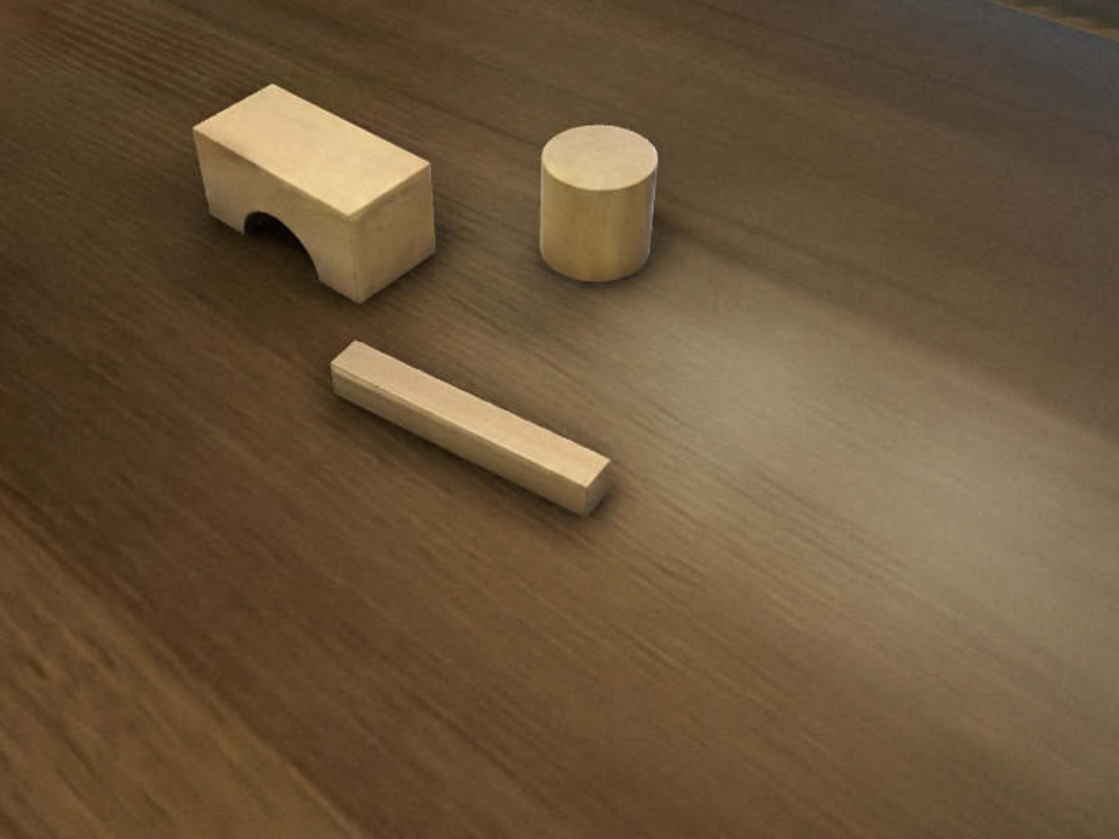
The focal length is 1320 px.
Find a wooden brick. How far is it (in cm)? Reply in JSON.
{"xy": [420, 413], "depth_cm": 29.7}
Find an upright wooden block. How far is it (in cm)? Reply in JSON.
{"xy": [621, 169], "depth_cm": 32.5}
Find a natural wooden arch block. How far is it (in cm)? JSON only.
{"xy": [373, 221], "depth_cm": 32.7}
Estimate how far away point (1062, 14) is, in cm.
42.0
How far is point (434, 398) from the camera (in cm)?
29.8
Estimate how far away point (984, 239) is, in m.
0.345
